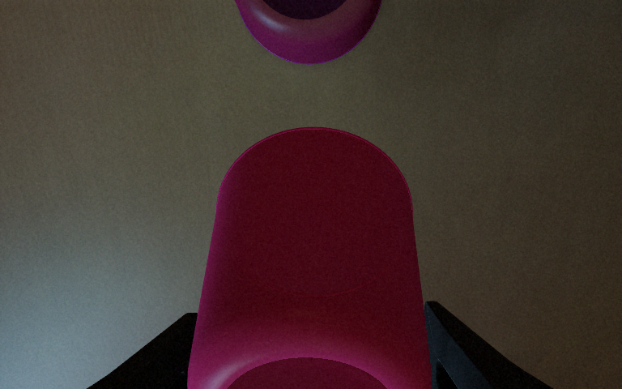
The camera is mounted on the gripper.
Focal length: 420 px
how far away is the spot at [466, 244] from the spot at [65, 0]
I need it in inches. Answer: Looks like 10.6 inches.
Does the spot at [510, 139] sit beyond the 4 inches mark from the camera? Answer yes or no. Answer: yes
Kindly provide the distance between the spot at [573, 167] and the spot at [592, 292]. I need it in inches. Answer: Close to 3.6 inches.
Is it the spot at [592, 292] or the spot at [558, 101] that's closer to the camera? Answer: I'd say the spot at [558, 101].
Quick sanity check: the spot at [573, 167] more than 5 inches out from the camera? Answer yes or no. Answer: yes
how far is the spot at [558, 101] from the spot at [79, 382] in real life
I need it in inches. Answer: 14.8 inches
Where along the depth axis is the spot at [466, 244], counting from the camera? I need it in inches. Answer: That's 10.5 inches.
